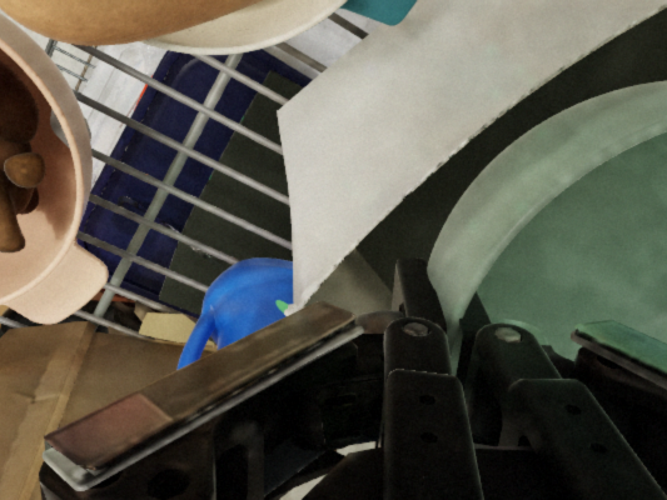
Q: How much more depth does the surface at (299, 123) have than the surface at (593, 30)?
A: 105 millimeters
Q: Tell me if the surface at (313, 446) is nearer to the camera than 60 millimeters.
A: No
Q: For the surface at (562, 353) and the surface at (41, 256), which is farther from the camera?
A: The surface at (41, 256)
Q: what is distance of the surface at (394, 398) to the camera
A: 99 millimeters
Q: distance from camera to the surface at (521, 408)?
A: 104 millimeters
